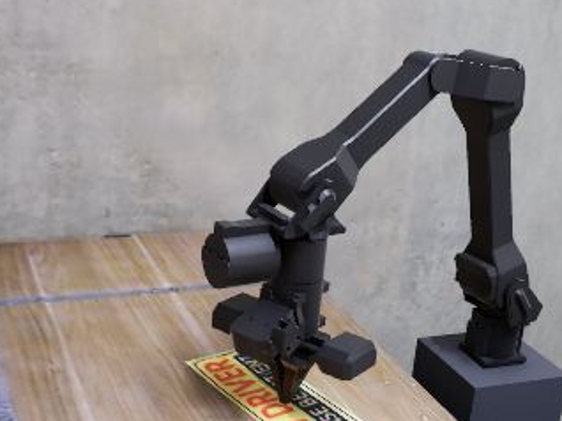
The picture puts the spot at pixel (283, 128) at a depth of 5 ft.
The direct distance between the spot at pixel (318, 115) and the spot at pixel (303, 190) works out to 2 ft.
The spot at pixel (230, 130) is at a depth of 5 ft.
Of the two, the spot at pixel (303, 190) and the spot at pixel (318, 115), the one nearest the camera is the spot at pixel (303, 190).
The distance between the lens and the spot at pixel (343, 262) is 6 ft.
The scene depth at the spot at pixel (297, 108) is 5 ft.
The Euclidean distance from the spot at pixel (343, 262) to the spot at pixel (283, 128) measures 1 ft.
Seen from the camera, the spot at pixel (78, 27) lies at a depth of 5 ft.
